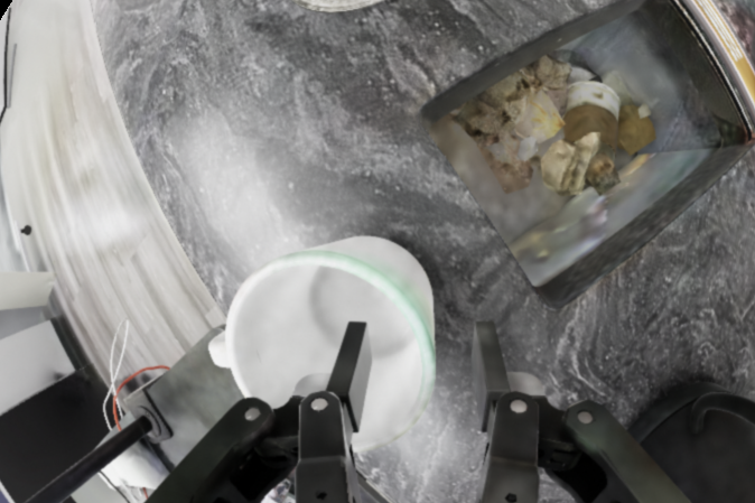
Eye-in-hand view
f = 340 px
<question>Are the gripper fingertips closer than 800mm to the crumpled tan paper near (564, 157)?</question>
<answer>Yes</answer>
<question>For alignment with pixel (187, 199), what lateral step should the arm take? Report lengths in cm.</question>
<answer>Left: 16.4cm</answer>
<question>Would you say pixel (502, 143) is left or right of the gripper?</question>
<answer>Right</answer>
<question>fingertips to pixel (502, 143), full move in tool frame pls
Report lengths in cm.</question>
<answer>Right: 9.3cm, up: 4.2cm and forward: 30.8cm</answer>
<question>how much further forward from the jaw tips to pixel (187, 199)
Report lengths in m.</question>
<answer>0.090m</answer>
